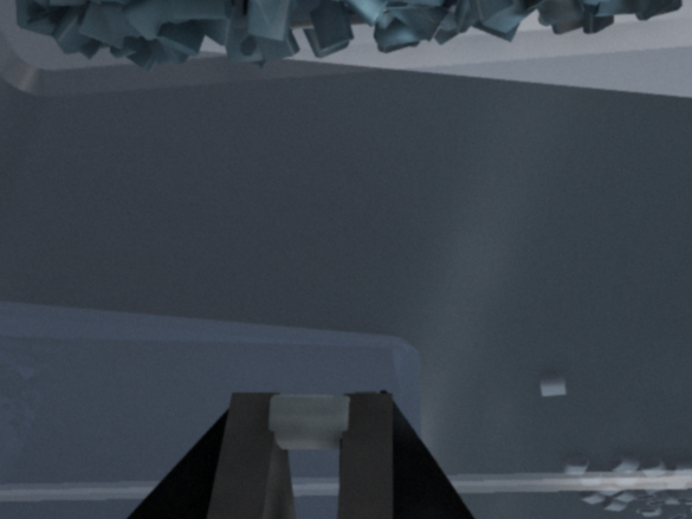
[INFO] point (199, 456) distance from viewpoint: 10 centimeters
[INFO] sensor-to-point (92, 13) distance: 17 centimeters
[INFO] measured depth of point (219, 32): 16 centimeters
[INFO] point (303, 417)/point (437, 2) farther from lens: point (437, 2)
